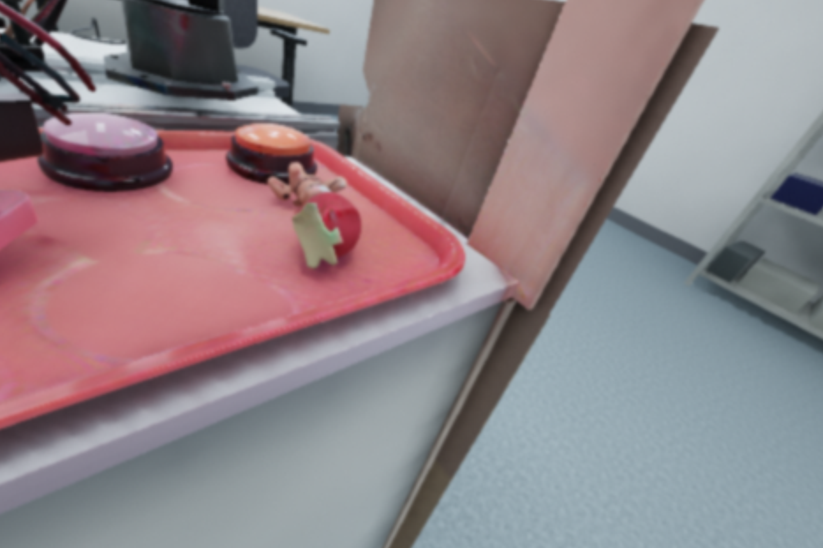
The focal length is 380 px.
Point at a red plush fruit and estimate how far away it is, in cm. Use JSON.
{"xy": [337, 228], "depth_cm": 24.7}
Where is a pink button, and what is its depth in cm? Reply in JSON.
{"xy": [120, 162], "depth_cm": 28.1}
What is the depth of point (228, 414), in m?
0.187
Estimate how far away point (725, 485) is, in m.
1.118
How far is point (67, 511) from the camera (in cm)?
16.4
